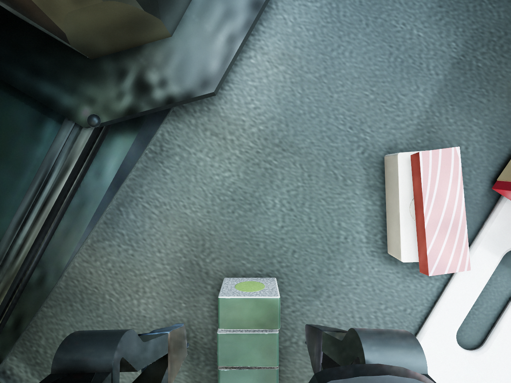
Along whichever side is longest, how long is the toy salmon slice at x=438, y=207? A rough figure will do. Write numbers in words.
seven centimetres
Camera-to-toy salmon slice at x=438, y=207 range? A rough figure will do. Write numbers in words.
nineteen centimetres
